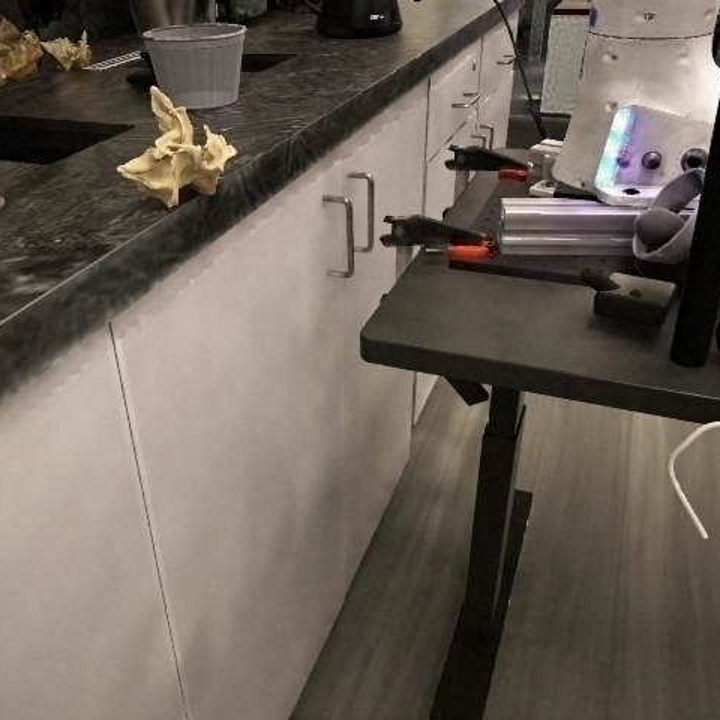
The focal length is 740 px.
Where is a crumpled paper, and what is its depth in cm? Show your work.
Position in the image: (63, 48)
Endpoints: (48, 58), (89, 48)
Apparent size = √((89 − 48)² + (58 − 48)²) = 42 px
Real size ≈ 6.5 cm
Depth = focal length × real size ÷ apparent size = 740 × 6.5 ÷ 42 = 114.5 cm
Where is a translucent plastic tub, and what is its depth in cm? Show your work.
Position in the image: (210, 54)
Endpoints: (153, 66), (241, 66)
Apparent size = 241 − 153 = 88 px
Real size ≈ 9.8 cm
Depth = focal length × real size ÷ apparent size = 740 × 9.8 ÷ 88 = 82.4 cm
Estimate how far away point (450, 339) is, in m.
0.626
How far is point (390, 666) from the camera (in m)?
1.194
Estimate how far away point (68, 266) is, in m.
0.476
